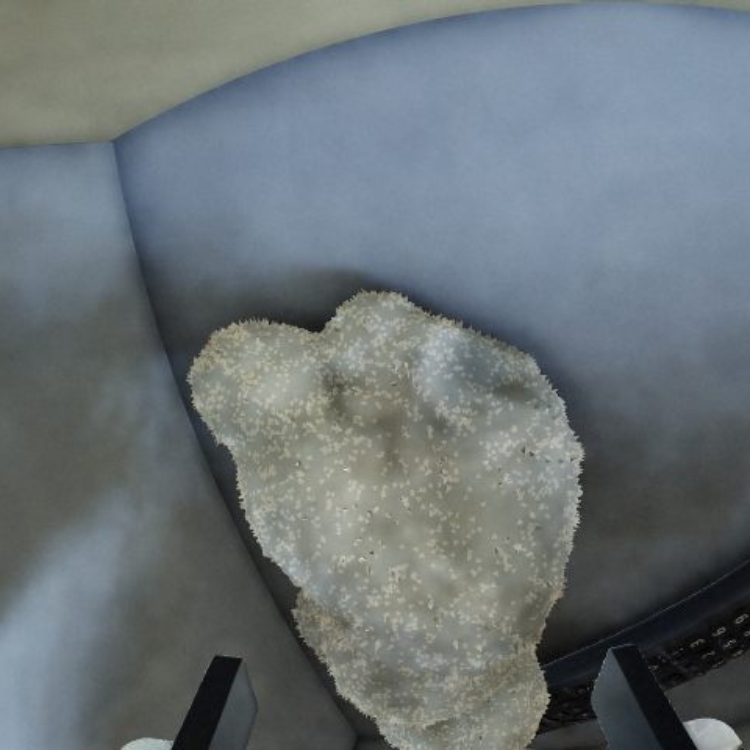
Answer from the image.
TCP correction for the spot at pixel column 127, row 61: Left 0.071 m and up 0.147 m.
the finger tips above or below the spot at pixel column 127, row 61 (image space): Below.
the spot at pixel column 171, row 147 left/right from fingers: Left 0.084 m.
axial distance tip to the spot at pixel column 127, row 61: 0.005 m.
